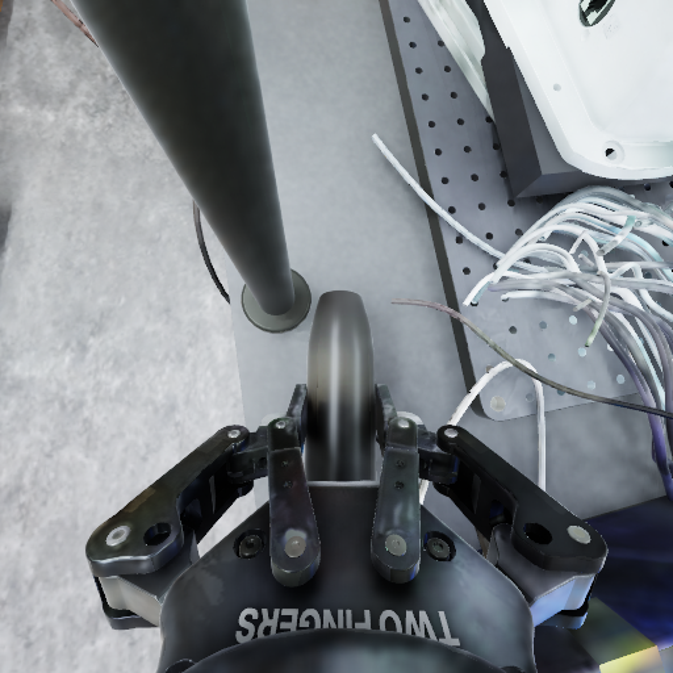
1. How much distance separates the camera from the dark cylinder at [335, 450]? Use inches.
6in
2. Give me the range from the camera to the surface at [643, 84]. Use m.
0.17m
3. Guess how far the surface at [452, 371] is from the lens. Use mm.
233mm
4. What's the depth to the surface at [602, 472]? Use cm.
23cm
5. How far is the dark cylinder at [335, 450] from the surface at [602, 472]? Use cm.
23cm
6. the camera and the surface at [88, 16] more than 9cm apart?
no
